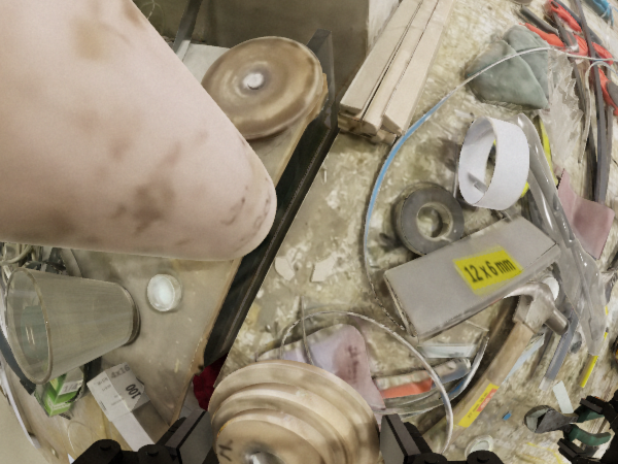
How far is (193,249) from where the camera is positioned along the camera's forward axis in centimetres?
11.5

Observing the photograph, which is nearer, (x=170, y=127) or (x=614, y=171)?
(x=170, y=127)

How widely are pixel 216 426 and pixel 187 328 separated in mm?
101

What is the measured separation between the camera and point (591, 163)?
23.4 cm

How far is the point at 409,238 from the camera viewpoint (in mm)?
243

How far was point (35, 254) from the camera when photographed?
0.233m

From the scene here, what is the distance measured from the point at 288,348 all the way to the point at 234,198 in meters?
0.179

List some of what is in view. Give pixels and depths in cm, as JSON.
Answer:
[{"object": "dark grey tape roll", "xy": [407, 219], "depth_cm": 24.5}, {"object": "translucent cup", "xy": [45, 303], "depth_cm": 10.8}, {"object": "white tape roll", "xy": [477, 136], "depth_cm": 24.0}, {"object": "grey box", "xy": [423, 298], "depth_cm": 19.7}]

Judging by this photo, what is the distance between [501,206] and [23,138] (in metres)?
0.281

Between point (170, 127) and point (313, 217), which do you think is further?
point (313, 217)

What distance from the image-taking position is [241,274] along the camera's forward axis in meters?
0.313

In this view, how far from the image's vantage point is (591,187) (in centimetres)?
23.8

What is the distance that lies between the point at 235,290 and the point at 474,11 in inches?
21.30

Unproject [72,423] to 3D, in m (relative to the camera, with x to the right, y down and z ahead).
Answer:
(-0.299, 0.241, 0.201)

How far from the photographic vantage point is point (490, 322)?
240 millimetres

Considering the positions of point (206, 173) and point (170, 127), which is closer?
point (170, 127)

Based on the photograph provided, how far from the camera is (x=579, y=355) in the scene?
21.4 centimetres

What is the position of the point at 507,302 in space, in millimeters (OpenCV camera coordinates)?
(213, 75, 240)
